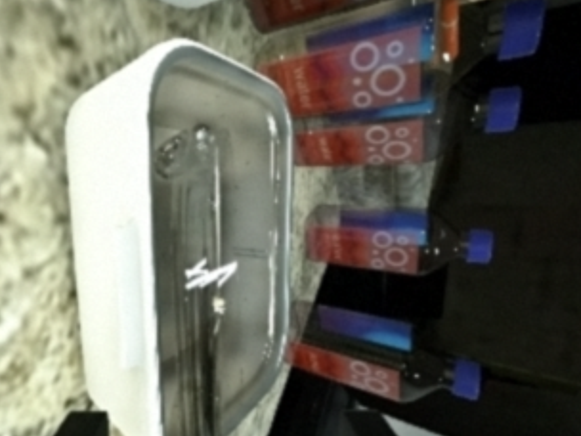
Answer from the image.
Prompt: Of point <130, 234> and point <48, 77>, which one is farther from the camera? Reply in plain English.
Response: Point <48, 77>, it's more distant.

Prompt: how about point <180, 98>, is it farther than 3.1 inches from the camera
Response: yep

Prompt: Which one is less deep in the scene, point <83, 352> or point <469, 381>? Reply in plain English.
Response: Point <83, 352> is in front.

